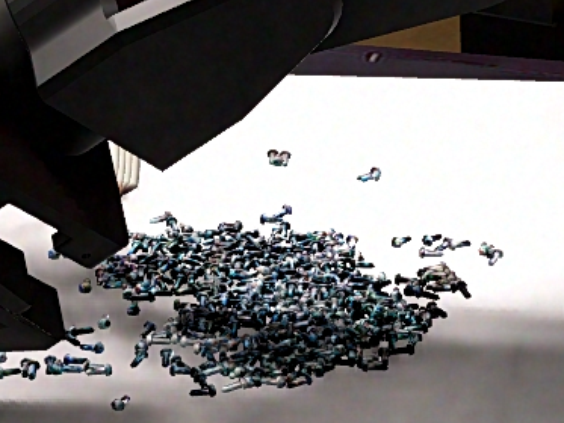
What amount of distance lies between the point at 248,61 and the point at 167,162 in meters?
0.05

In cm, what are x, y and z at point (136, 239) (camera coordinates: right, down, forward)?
(-4.6, 0.9, 96.0)

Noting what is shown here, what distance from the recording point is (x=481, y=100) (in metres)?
1.04

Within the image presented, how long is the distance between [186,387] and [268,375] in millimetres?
24

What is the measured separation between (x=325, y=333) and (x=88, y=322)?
74 millimetres

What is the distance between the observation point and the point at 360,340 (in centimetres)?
89.4

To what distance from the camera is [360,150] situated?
101.3cm

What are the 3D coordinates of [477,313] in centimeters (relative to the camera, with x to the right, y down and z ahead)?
(5.9, 3.1, 91.2)

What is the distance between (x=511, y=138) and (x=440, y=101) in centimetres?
3.8

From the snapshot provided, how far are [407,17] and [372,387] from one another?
11.6 cm

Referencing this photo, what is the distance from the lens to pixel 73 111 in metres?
0.82

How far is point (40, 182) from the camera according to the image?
829 millimetres

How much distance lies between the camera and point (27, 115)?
83.2 cm

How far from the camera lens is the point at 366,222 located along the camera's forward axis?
966 mm

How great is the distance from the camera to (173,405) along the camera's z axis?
2.862ft

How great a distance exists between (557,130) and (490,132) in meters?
0.02

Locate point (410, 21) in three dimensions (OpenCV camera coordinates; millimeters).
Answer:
(36, -53, 830)

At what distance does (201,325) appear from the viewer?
0.91 metres
